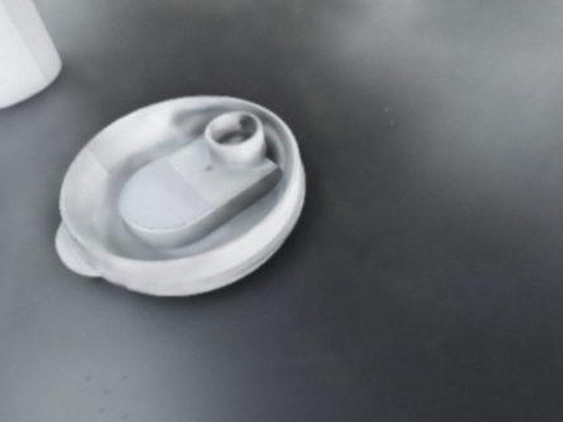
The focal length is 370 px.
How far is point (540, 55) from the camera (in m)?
0.190
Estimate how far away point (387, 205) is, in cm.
13.7
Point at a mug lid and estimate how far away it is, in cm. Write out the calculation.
Position in the image: (236, 194)
Edges: (60, 196), (304, 196)
Apparent size = 304 - 60 = 244 px
Physical size ≈ 8.6 cm
Depth = focal length × physical size / apparent size = 370 × 8.6 / 244 = 13.0 cm
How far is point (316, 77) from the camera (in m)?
0.198
